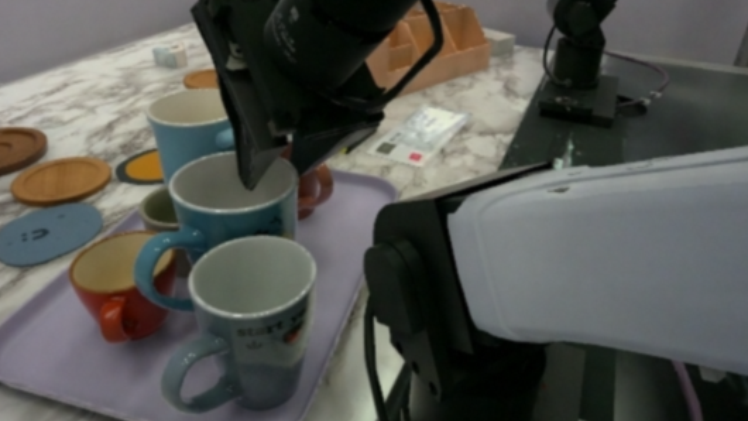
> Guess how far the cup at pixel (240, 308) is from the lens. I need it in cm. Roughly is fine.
34 cm
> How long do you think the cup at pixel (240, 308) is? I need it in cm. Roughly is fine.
9 cm
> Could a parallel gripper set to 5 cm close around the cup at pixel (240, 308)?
Nope
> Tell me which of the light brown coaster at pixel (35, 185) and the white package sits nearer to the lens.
The light brown coaster
